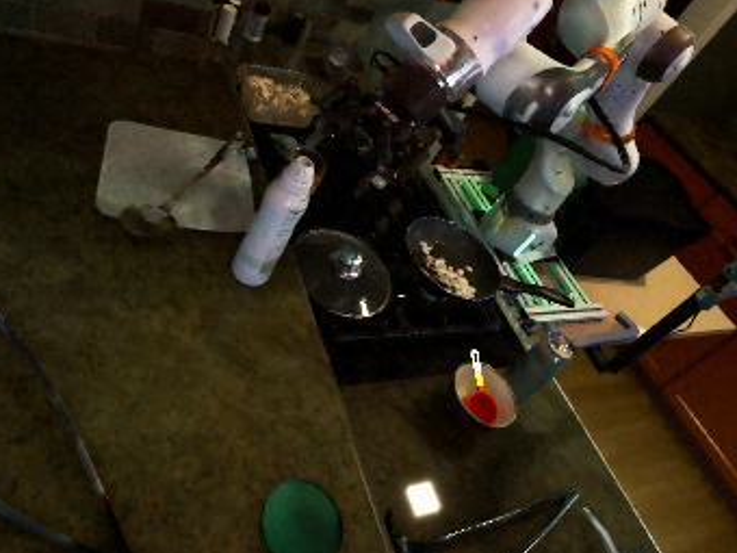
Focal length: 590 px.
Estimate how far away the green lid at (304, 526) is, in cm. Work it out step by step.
Real size ≈ 8.6 cm
Opposite edges: (260, 526), (342, 526)
Apparent size = 342 - 260 = 82 px
Distance from the camera = focal length * real size / apparent size = 590 * 8.6 / 82 = 61.9 cm
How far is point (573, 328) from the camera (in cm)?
141.7
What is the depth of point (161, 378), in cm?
63.8
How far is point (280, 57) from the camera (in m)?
1.622
